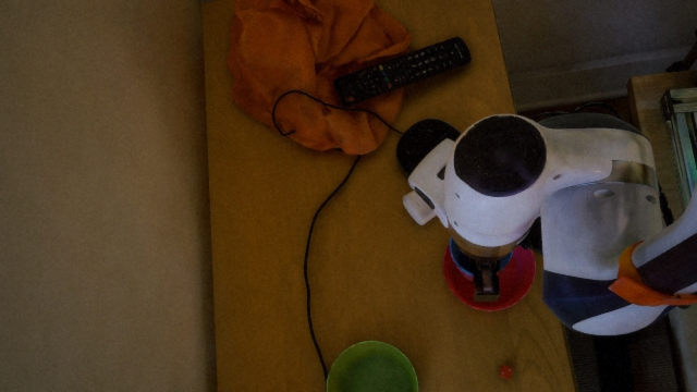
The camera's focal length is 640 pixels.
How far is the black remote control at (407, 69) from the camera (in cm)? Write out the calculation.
Real size ~ 21.8 cm
Opposite edges: (336, 94), (468, 48)
Apparent size = sqrt((468 - 336)**2 + (94 - 48)**2) = 140 px
Depth = focal length * real size / apparent size = 640 * 21.8 / 140 = 99.7 cm
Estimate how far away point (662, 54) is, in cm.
156.8
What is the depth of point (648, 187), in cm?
51.9
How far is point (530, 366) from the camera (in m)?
0.844
